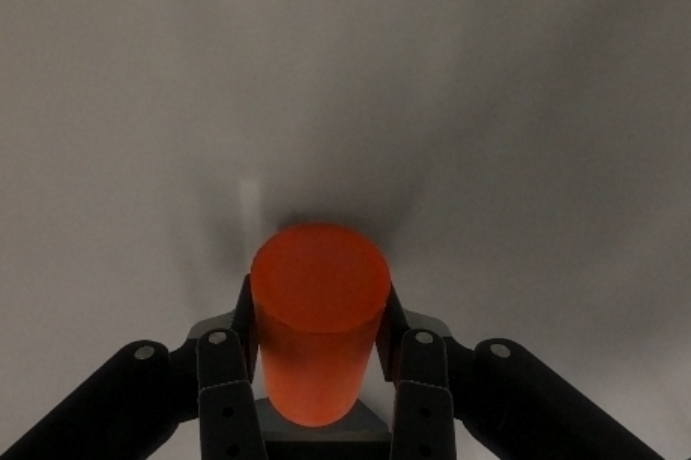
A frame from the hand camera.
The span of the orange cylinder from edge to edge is 4.2 cm.
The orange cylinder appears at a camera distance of 11.7 cm.
